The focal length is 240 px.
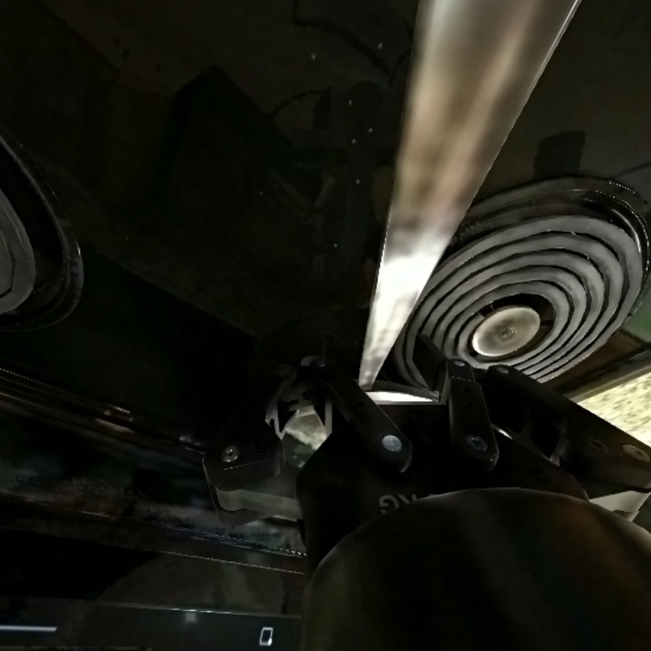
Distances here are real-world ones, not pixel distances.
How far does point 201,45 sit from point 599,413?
65.5 centimetres

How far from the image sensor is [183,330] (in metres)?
0.23

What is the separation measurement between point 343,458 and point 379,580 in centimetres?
3.9

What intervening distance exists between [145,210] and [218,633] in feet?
1.32

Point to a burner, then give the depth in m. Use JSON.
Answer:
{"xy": [596, 324], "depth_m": 0.198}

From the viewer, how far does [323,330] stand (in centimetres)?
22.5

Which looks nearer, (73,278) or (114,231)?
(114,231)

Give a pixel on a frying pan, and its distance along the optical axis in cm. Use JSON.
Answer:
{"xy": [492, 75], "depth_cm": 5.2}

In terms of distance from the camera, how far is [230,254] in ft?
0.60

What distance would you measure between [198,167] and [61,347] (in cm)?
24.1

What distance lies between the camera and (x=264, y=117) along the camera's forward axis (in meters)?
0.14

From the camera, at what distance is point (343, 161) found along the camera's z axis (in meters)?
0.15

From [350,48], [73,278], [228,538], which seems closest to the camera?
[350,48]

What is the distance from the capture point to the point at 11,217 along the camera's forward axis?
0.518ft

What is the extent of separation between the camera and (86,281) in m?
0.20

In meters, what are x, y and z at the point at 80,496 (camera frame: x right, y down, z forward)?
(-0.262, 0.183, 0.258)

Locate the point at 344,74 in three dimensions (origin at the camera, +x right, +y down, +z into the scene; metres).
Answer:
(0.011, -0.132, 0.125)

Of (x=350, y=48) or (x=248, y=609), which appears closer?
(x=350, y=48)

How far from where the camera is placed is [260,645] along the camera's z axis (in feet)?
0.84
